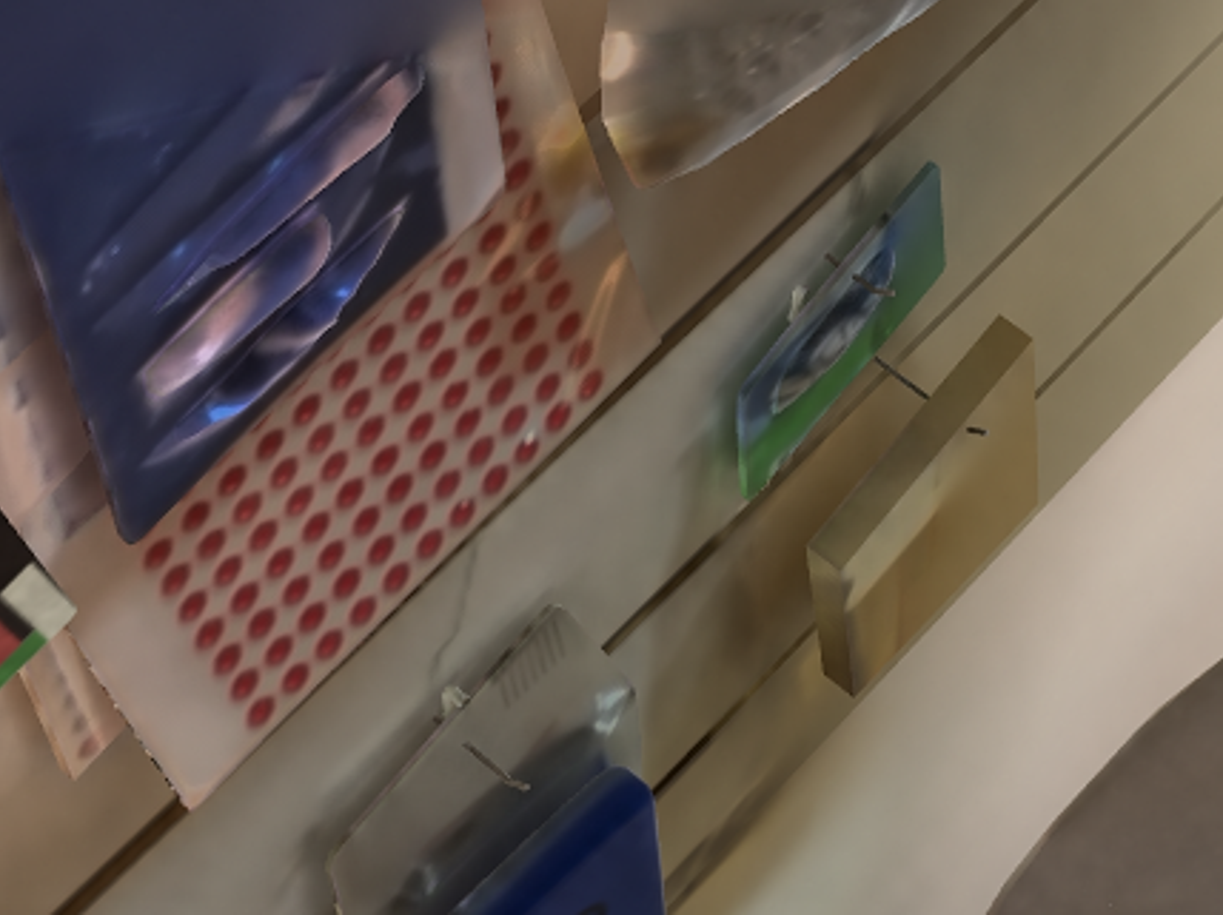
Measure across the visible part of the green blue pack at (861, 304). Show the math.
Physical size ≈ 6.3 cm
Endpoints: (738, 451), (942, 208)
Size in the image = √((942 − 738)² + (451 − 208)²) = 317 px
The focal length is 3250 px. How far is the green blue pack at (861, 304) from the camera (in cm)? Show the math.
Distance from the camera = focal length × physical size / size in the image = 3250 × 6.3 / 317 = 64.6 cm
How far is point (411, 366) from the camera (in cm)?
45.8
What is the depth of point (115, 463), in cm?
39.3
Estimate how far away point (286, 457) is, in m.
0.45
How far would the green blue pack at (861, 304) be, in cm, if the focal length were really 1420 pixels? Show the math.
Distance from the camera = focal length × physical size / size in the image = 1420 × 6.3 / 317 = 28.2 cm
